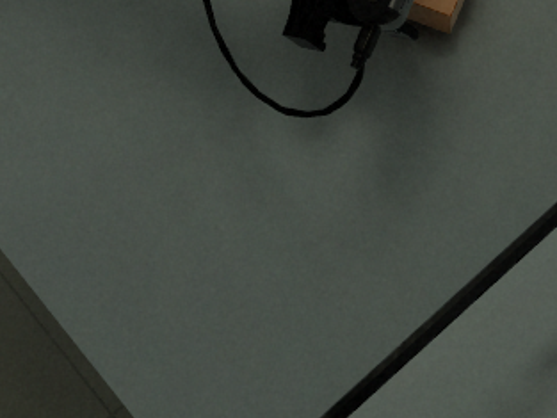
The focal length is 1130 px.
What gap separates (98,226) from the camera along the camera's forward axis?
76.4cm

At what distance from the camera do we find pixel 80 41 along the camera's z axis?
0.784 metres

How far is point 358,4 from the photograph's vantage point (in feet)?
1.916

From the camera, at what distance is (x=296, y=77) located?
0.761 m

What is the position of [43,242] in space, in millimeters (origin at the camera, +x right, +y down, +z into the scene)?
(-161, 23, 767)

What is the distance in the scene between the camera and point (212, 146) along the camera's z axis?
761mm

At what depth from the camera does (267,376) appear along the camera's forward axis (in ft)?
2.415

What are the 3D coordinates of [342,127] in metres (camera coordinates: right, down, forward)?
(0.042, -0.055, 0.752)

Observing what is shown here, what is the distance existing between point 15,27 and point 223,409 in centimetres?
30.5

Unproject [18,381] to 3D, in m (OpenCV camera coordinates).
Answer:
(-0.350, 0.231, 1.525)

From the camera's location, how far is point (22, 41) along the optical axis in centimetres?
78.9

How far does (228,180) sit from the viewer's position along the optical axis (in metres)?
0.757

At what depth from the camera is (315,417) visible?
729mm

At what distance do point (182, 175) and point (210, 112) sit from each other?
1.84 inches

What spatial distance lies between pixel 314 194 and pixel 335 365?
11.0 centimetres
